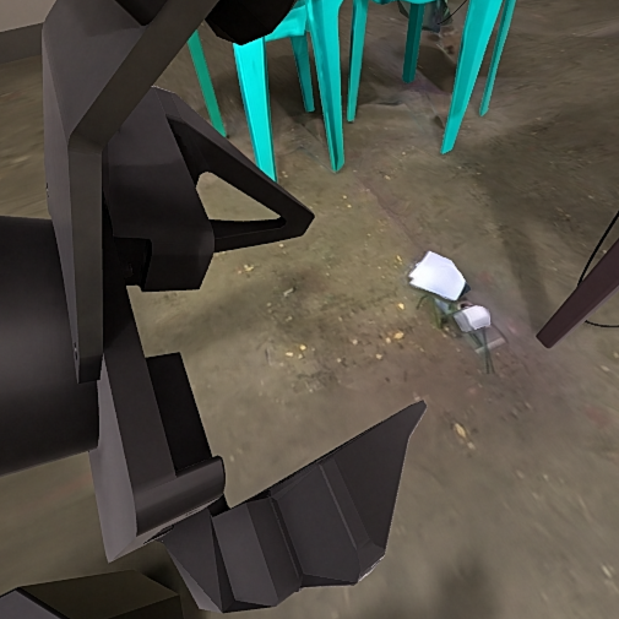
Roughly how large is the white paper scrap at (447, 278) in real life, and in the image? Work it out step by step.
Physical size ~ 14.0 cm
Endpoints: (414, 266), (470, 287)
Apparent size = sqrt((470 - 414)**2 + (287 - 266)**2) = 60 px
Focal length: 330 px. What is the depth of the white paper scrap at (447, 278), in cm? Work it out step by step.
Depth = focal length * physical size / apparent size = 330 * 14.0 / 60 = 77.0 cm
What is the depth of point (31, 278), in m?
0.059
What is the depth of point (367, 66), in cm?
152.1
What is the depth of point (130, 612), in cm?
38.0
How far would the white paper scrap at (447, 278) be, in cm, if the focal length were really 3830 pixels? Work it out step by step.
Depth = focal length * physical size / apparent size = 3830 * 14.0 / 60 = 893.7 cm
